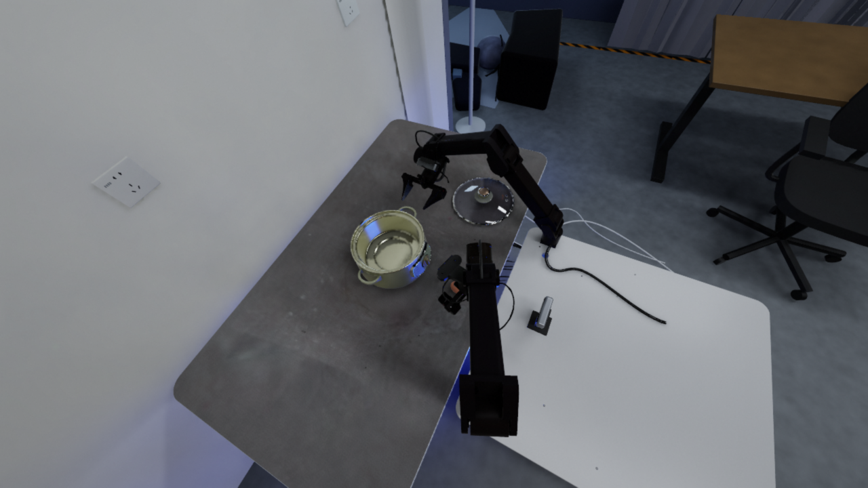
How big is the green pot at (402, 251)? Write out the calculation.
Real span ~ 27.0 cm
Edges: (379, 212), (401, 287)
Span in pixels = sqrt((401 - 379)**2 + (287 - 212)**2) = 78 px
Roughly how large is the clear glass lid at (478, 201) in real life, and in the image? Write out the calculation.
Real span ~ 23.9 cm
Edges: (452, 201), (514, 201)
Span in pixels = 514 - 452 = 62 px
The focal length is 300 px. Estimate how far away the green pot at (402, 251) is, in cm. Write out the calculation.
Distance from the camera = focal length * real span / span in pixels = 300 * 27.0 / 78 = 103.8 cm
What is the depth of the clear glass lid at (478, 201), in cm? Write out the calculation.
Distance from the camera = focal length * real span / span in pixels = 300 * 23.9 / 62 = 115.6 cm
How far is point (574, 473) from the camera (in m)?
0.72
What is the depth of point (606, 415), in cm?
77.0
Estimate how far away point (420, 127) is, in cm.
144.7
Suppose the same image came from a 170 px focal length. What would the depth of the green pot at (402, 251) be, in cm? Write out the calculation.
Distance from the camera = focal length * real span / span in pixels = 170 * 27.0 / 78 = 58.8 cm
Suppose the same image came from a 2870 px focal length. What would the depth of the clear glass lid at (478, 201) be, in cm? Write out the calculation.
Distance from the camera = focal length * real span / span in pixels = 2870 * 23.9 / 62 = 1106.3 cm
